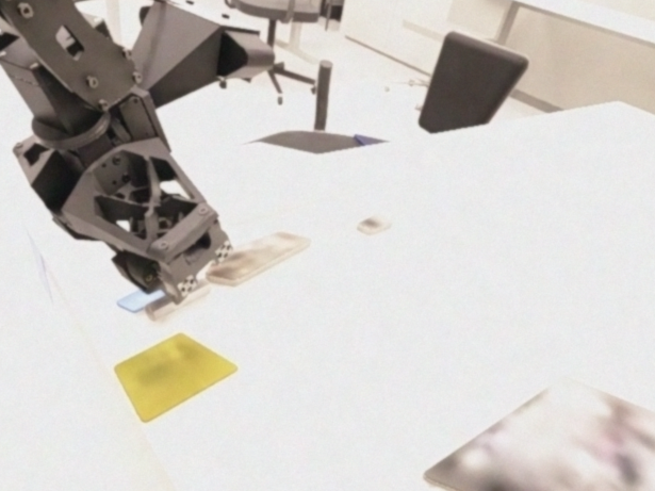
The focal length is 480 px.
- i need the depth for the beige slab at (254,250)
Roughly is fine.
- 0.46 m, roughly.
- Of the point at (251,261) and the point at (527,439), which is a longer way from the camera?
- That would be the point at (251,261).
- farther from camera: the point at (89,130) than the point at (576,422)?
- no
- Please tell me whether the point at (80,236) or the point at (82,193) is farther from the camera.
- The farther one is the point at (80,236).
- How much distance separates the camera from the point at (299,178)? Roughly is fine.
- 0.58 m from the camera.
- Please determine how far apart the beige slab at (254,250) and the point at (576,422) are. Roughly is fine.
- Estimated: 0.31 m.
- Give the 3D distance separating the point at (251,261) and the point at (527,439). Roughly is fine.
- Somewhere around 0.27 m.
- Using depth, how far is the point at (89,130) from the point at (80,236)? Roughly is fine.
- The distance is about 0.10 m.
